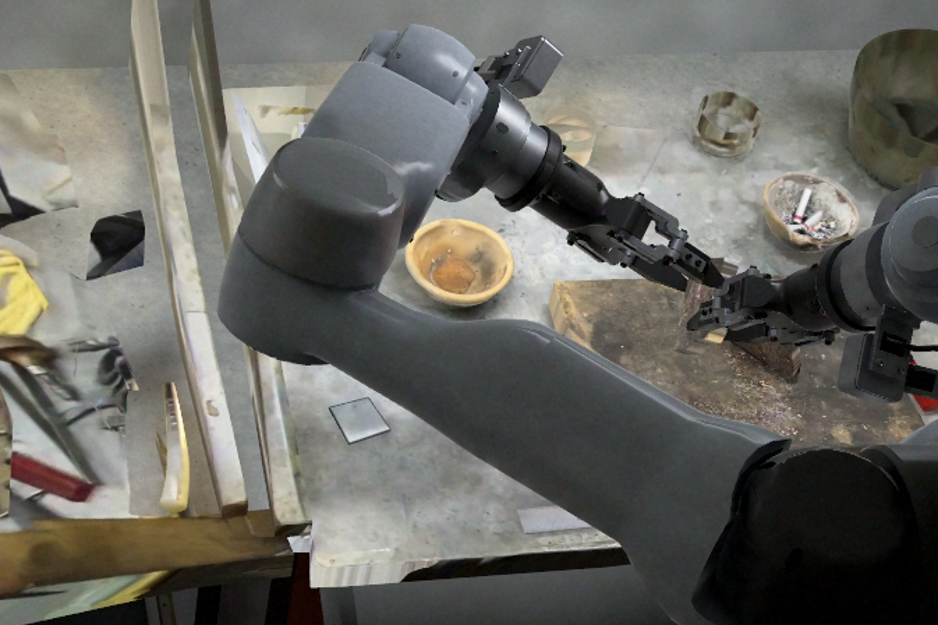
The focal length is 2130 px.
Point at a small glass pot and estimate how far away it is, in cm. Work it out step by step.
Location: (728, 119)
Endpoints: (697, 115), (756, 135)
Apparent span = √((756 − 697)² + (135 − 115)²) = 62 px
Actual span ≈ 6.2 cm
Depth = focal length × actual span / apparent span = 2130 × 6.2 / 62 = 213.0 cm
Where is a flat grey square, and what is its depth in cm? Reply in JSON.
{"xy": [361, 420], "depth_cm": 180.4}
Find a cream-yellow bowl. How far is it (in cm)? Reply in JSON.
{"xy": [453, 247], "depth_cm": 193.2}
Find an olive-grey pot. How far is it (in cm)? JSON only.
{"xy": [935, 78], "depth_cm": 216.6}
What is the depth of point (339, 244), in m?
1.231
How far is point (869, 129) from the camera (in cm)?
206.2
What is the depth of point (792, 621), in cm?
115.9
